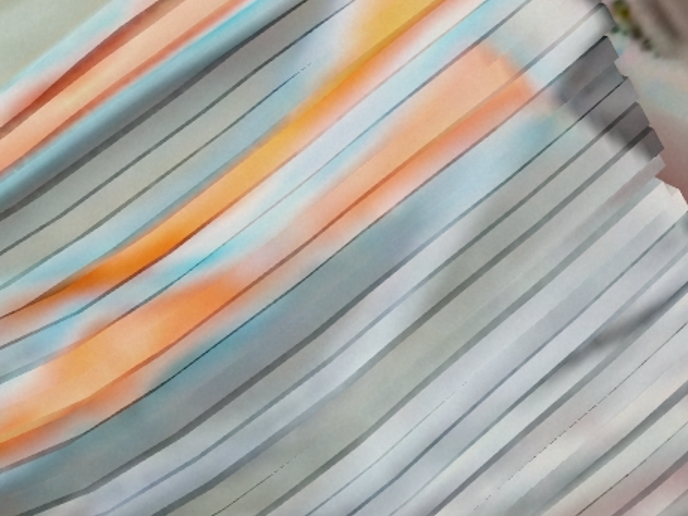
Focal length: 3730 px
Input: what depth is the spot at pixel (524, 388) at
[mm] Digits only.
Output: 592
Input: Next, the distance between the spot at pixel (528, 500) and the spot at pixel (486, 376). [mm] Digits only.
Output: 23
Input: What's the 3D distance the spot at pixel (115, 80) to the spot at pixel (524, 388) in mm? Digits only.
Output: 87
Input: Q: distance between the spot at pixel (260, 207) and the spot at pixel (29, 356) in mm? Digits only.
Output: 41
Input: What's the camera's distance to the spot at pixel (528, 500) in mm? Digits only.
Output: 597
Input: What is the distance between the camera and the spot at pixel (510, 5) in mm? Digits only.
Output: 572
